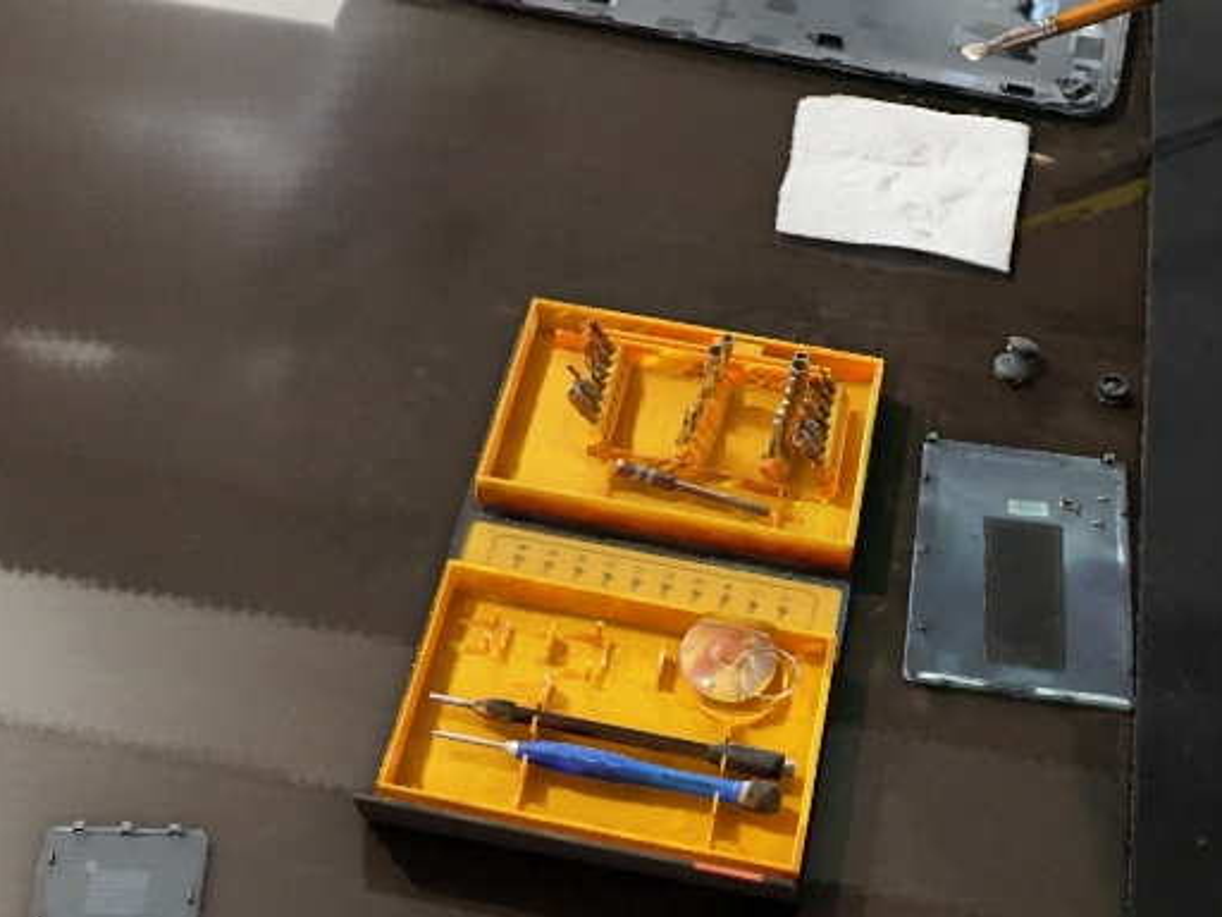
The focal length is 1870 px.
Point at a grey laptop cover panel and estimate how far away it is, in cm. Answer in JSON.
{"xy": [984, 614], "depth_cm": 70.8}
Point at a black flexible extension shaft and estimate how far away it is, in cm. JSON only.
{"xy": [745, 762], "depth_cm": 65.3}
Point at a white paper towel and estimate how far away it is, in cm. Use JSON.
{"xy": [872, 165], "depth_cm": 84.7}
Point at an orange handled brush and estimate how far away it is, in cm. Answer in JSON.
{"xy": [1006, 41], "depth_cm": 80.5}
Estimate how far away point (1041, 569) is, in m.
0.721
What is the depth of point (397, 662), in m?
0.693
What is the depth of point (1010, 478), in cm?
74.7
